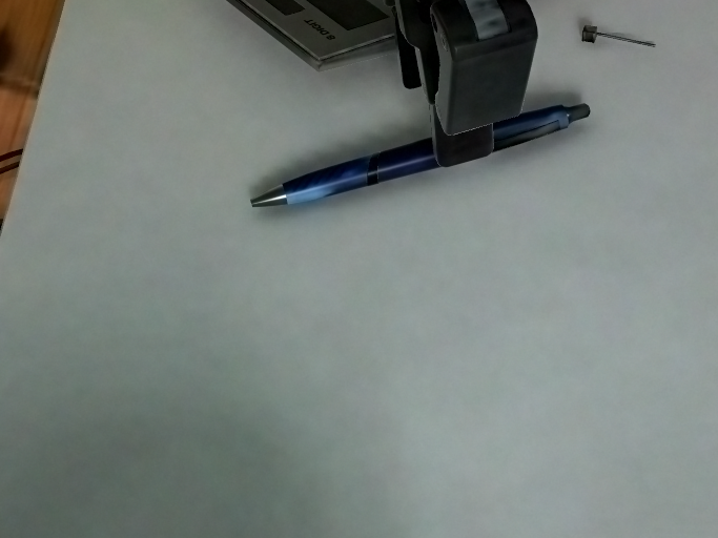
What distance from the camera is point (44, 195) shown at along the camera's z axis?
51.5 cm

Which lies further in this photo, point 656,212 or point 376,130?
point 376,130

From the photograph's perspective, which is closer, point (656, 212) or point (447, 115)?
point (447, 115)

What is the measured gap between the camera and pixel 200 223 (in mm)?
497

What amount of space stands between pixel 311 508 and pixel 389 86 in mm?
200

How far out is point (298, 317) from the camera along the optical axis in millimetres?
463

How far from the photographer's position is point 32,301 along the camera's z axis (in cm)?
48.1

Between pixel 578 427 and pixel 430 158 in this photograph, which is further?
pixel 430 158

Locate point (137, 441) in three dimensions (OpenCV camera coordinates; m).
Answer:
(-0.077, 0.060, 0.437)

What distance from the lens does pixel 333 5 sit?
538 mm

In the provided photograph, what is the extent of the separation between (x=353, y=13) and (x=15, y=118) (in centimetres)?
118.5

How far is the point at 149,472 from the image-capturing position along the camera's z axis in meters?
0.428

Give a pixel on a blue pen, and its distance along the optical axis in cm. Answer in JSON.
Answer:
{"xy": [354, 173], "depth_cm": 49.2}

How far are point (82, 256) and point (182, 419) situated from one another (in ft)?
0.294

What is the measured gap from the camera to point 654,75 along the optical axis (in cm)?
52.5

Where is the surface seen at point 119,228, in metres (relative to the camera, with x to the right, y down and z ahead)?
(-0.094, -0.016, 0.500)

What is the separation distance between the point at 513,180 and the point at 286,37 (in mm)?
111

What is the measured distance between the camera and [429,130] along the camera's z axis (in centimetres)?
51.7
